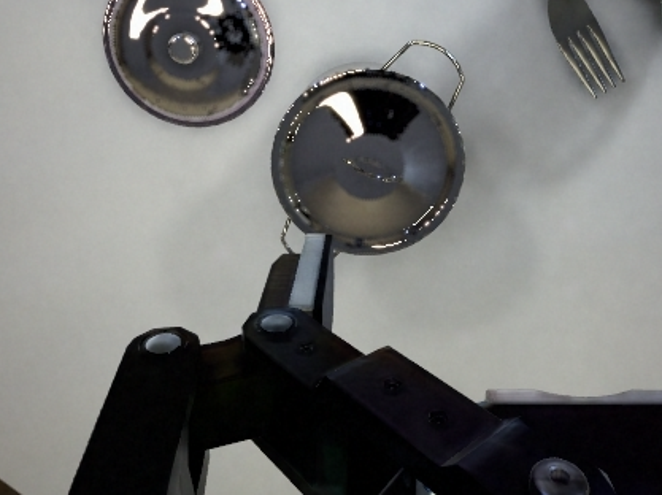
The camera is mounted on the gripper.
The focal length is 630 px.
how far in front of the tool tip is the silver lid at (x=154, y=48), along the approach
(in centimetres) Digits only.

20.6

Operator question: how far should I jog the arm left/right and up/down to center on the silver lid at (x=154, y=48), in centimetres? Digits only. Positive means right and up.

[-15.2, 2.2]

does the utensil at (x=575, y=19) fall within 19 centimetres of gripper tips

No

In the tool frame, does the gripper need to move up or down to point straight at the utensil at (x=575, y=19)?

up

